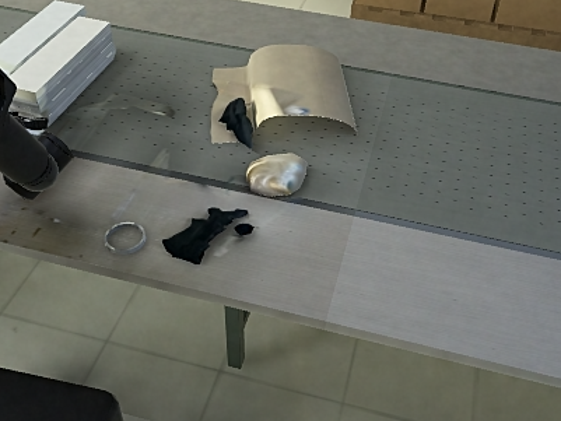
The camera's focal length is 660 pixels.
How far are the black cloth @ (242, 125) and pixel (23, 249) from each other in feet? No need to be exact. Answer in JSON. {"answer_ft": 2}
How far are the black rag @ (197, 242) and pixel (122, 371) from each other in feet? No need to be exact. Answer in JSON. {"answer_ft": 3}
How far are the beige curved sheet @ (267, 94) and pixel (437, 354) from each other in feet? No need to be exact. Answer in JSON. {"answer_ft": 3}
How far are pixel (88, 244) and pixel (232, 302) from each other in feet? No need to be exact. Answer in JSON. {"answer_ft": 1}
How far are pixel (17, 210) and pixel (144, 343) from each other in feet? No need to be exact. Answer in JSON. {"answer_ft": 3}
